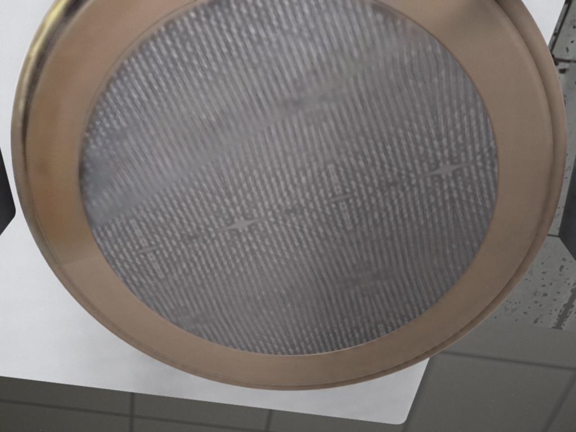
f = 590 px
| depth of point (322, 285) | 8.3 centimeters |
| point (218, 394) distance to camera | 19.6 centimeters |
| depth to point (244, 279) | 8.3 centimeters |
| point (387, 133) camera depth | 7.1 centimeters |
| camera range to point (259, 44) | 6.6 centimeters |
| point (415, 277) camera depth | 8.2 centimeters |
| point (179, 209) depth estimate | 7.7 centimeters |
